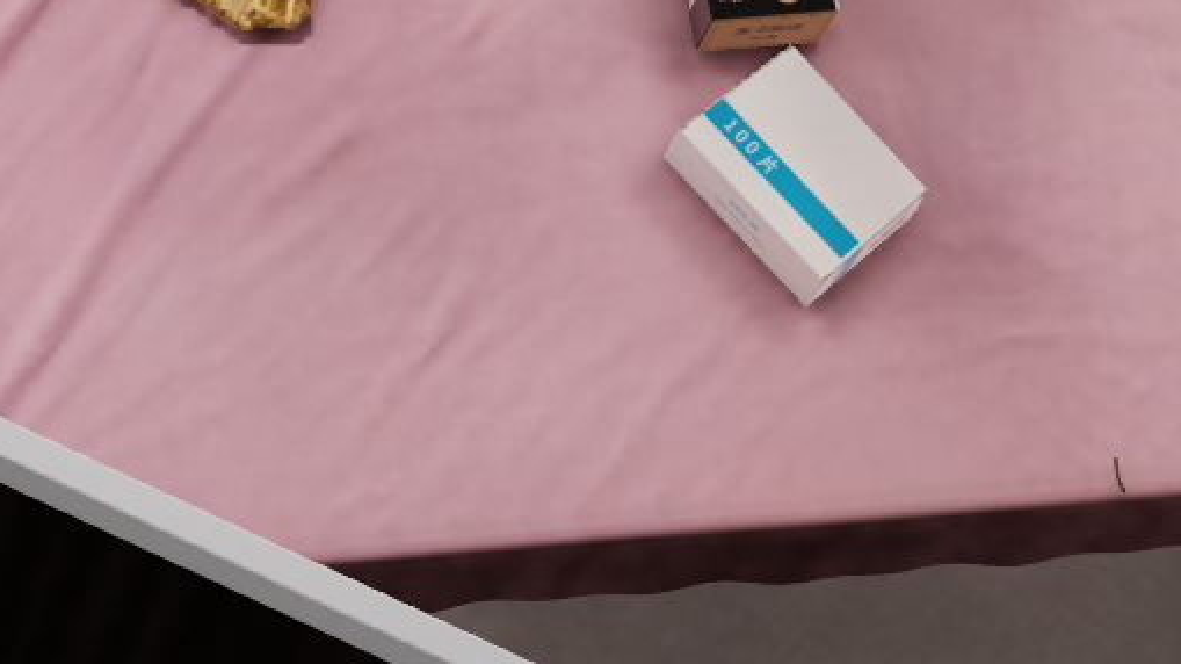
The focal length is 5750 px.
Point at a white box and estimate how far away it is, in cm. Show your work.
Position in the image: (766, 152)
Opposite edges: (724, 96), (870, 252)
Span in pixels = sqrt((870 - 724)^2 + (252 - 96)^2) = 214 px
Actual span: about 13.0 cm
Distance = focal length * actual span / span in pixels = 5750 * 13.0 / 214 = 349.3 cm
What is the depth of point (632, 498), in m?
3.463
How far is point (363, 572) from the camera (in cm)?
344.7
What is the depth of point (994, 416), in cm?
351.6
